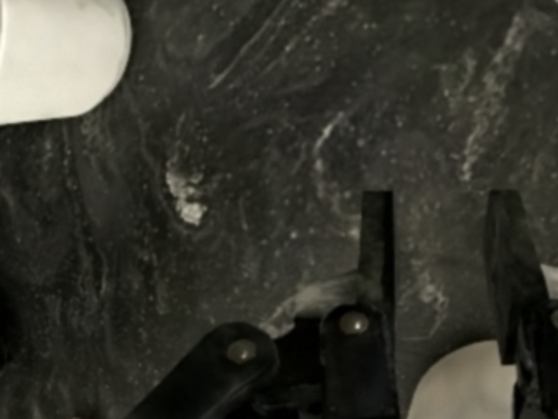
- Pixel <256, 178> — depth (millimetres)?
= 251
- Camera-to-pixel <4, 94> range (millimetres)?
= 193
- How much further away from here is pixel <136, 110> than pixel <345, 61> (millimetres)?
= 42
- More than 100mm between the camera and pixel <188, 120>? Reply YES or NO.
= YES.
